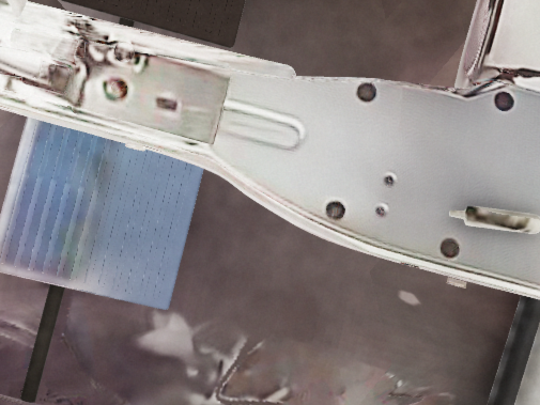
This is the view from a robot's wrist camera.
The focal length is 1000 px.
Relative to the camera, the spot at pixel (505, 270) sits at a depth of 41.8 cm.
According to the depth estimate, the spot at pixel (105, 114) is 40.8 cm from the camera.
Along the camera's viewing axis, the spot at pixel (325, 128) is 41.6 cm out.
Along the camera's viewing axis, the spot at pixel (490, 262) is 41.8 cm out.
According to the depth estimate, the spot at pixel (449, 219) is 41.7 cm from the camera.
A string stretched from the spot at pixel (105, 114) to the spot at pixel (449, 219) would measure 14.9 cm.
